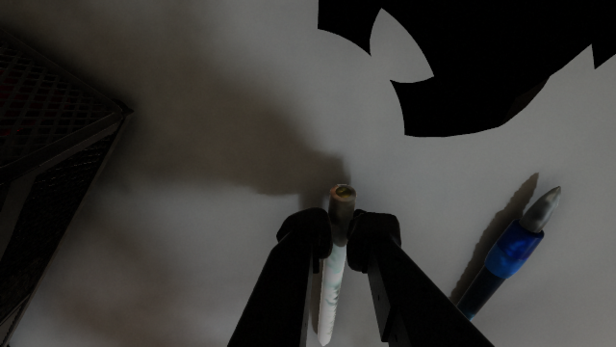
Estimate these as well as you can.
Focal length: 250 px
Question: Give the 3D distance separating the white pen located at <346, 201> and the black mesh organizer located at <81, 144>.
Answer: I'd say 7.4 cm.

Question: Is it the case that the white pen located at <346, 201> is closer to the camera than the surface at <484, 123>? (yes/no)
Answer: No

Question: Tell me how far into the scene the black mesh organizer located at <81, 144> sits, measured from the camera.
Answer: I'd estimate 6.7 cm.

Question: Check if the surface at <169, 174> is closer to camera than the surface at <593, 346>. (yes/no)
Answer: Yes

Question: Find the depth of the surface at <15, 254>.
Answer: About 7.9 cm.

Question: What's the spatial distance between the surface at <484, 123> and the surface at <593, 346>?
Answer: I'd say 27.0 cm.

